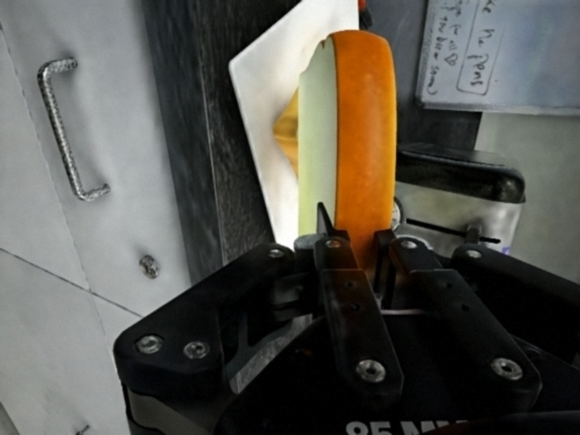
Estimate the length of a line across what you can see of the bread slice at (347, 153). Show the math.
Physical size ≈ 7.1 cm
Opposite edges: (347, 30), (347, 230)
Size in pixels = 230 - 30 = 200 px
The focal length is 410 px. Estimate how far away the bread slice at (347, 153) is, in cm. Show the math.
Depth = focal length · physical size / size in pixels = 410 · 7.1 / 200 = 14.6 cm
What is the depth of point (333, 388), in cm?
7.8
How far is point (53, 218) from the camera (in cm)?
41.9
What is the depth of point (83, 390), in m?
0.62
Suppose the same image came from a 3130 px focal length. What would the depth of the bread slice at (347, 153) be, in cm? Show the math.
Depth = focal length · physical size / size in pixels = 3130 · 7.1 / 200 = 111.1 cm
